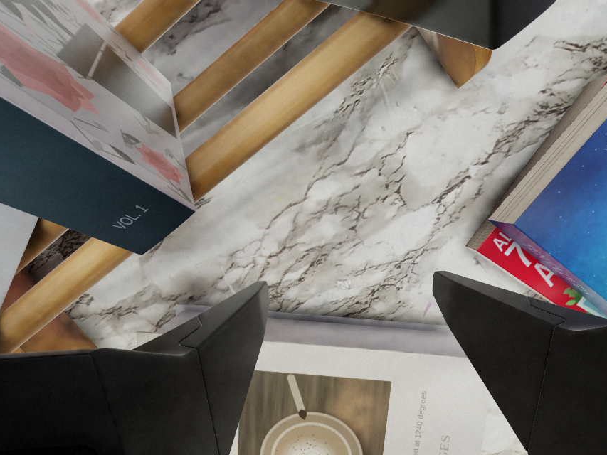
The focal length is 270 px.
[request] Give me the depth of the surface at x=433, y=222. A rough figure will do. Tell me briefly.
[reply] Around 19 cm.
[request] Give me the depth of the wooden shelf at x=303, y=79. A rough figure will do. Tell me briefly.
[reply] Around 9 cm.
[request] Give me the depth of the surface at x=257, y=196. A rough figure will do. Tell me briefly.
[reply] Around 20 cm.
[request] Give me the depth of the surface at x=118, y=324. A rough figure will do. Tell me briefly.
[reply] Around 23 cm.
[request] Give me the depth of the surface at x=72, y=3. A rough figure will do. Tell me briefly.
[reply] Around 12 cm.
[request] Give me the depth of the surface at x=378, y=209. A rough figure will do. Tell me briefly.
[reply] Around 19 cm.
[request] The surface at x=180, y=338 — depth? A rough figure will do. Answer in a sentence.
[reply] It's 6 cm away.
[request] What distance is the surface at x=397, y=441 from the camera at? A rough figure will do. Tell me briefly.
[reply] Around 17 cm.
